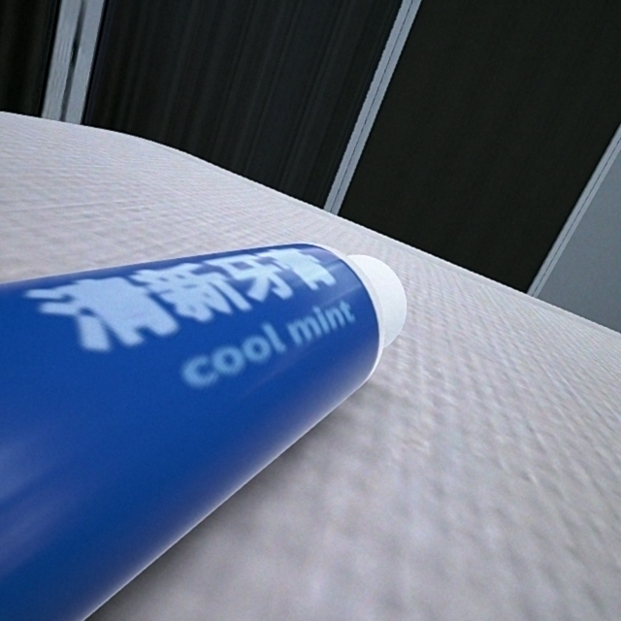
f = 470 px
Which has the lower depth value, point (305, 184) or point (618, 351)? Point (618, 351).
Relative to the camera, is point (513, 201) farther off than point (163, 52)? Yes.
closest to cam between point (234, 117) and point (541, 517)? Point (541, 517).
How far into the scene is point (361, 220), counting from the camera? About 1103 mm.
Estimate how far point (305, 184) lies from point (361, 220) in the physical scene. About 163 mm.
